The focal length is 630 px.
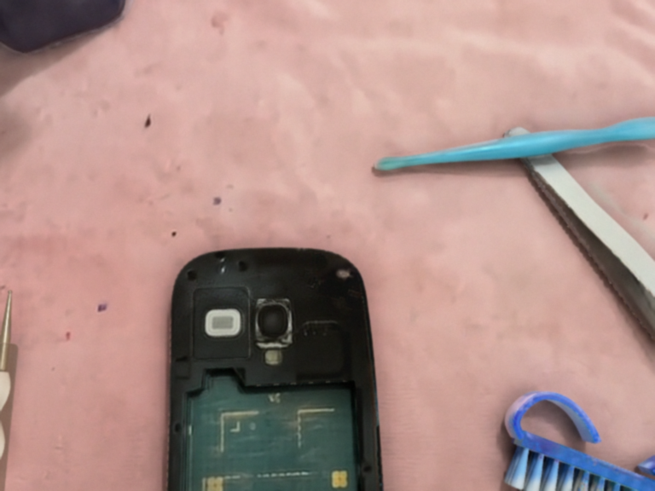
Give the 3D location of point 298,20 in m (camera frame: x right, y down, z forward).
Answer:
(-0.010, -0.081, 0.225)

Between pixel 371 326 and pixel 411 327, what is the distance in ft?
0.042

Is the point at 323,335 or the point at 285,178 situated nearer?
the point at 323,335

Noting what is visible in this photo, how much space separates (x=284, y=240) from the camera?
205 millimetres

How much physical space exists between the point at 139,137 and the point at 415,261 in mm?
102

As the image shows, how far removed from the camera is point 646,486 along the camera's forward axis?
7.02 inches

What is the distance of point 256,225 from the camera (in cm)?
20.6

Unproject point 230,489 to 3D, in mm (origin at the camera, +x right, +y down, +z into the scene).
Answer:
(-28, 70, 180)

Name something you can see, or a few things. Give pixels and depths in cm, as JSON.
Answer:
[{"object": "blue nail brush", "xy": [538, 479], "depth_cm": 17.9}, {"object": "turquoise cuticle pusher", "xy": [546, 145], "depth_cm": 20.3}, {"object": "metal tweezers", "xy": [632, 273], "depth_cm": 19.4}]

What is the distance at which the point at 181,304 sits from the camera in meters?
0.189

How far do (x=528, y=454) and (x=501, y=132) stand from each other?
105 millimetres

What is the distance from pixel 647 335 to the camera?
200 millimetres

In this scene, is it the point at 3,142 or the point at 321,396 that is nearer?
the point at 321,396

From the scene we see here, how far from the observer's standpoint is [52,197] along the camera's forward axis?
20.7 centimetres

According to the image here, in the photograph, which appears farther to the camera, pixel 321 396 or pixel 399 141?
pixel 399 141

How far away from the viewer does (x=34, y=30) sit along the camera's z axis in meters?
0.217

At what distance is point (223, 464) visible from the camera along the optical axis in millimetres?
182

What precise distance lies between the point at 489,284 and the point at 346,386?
5.7 cm
